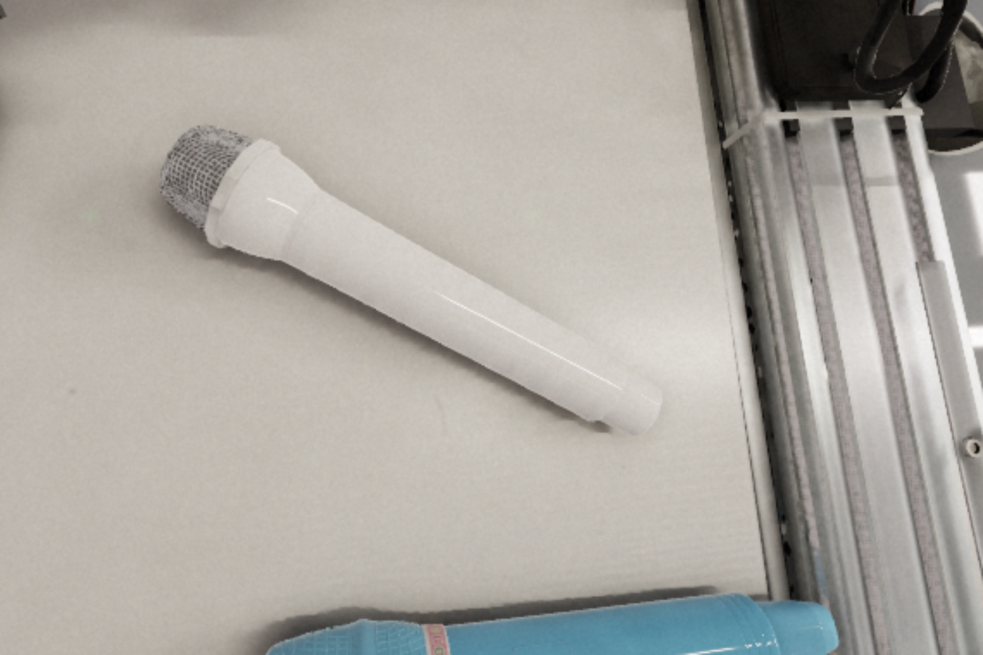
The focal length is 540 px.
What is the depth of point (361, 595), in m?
0.233
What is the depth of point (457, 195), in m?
0.268
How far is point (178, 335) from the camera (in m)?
0.245
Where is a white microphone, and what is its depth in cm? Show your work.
Position in the image: (275, 204)
Endpoints: (166, 158), (658, 388)
Apparent size = sqrt((658 - 166)**2 + (388 - 158)**2) = 543 px
Actual size ~ 22.8 cm
Depth = focal length * actual size / apparent size = 540 * 22.8 / 543 = 22.7 cm
